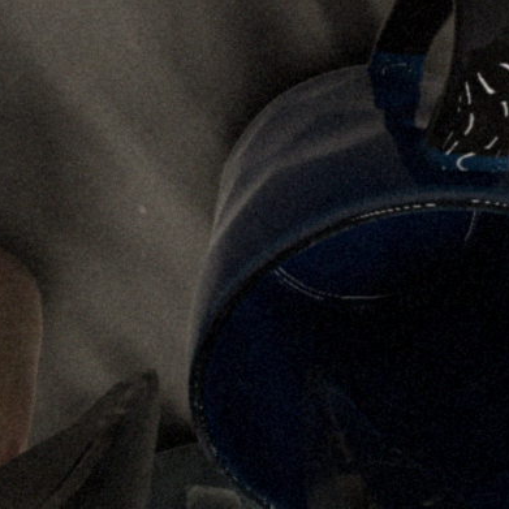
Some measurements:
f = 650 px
How big is the sideways gap from the hand to the point at <465, 83>, and which way (cm)? Return JSON. Count right as positive.
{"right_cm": 3.7}
Determine the left-right offset of the point at <25, 145> from the fingertips. Give it in cm. Return JSON. Count right as positive.
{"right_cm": -6.2}
Is the point at <266, 323> positioned less than 3 centimeters from the arm's fingertips? Return JSON.
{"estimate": false}
From the fingertips, how far forward (along the gripper axis) is the point at <25, 145> (cm)? Return JSON.
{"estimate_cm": 7.5}
